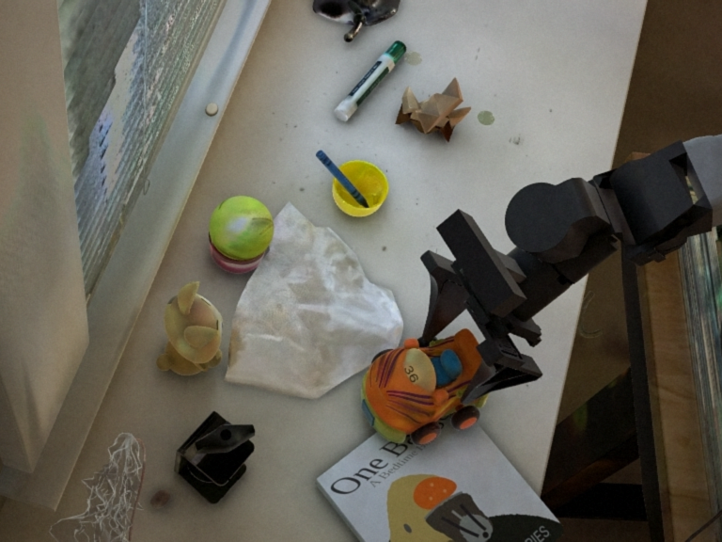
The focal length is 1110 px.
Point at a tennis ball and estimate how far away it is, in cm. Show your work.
Position in the image: (248, 231)
Opposite edges: (208, 227), (273, 227)
Size in the image = 273 - 208 = 65 px
True size ≈ 6.1 cm
Depth = focal length · true size / size in the image = 1110 · 6.1 / 65 = 104.2 cm
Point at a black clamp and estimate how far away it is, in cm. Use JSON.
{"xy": [224, 443], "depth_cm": 91.2}
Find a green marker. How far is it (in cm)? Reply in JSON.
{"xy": [378, 75], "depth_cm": 122.6}
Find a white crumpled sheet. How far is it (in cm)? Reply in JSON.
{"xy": [326, 291], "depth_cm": 110.3}
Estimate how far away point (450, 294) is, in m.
1.021
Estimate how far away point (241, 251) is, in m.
1.054
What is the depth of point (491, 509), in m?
1.049
